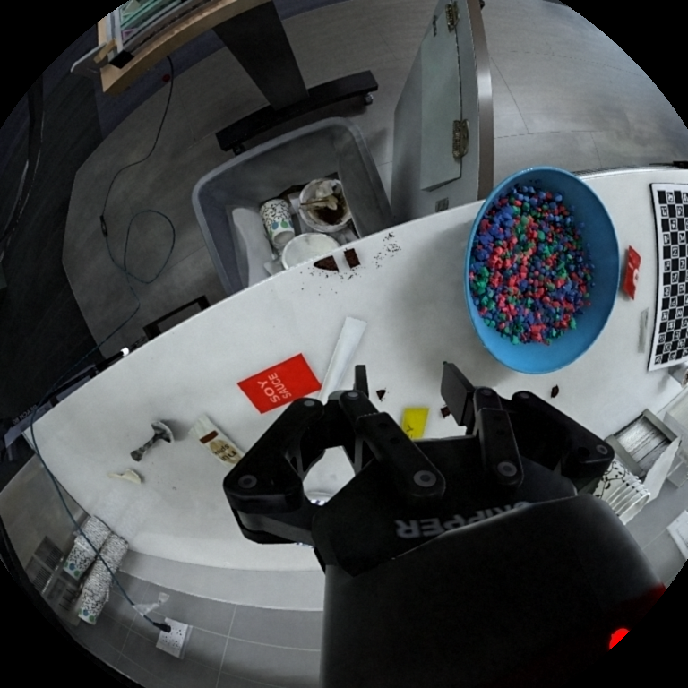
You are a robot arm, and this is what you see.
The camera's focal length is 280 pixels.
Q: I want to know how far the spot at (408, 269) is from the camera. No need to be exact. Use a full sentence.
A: From the lens, the spot at (408, 269) is about 10 in away.
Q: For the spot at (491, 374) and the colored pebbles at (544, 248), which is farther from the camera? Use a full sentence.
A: In terms of distance to the camera, between the spot at (491, 374) and the colored pebbles at (544, 248) the larger belongs to the spot at (491, 374).
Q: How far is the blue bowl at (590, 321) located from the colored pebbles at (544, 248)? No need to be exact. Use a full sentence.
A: The distance from the blue bowl at (590, 321) to the colored pebbles at (544, 248) is 3 in.
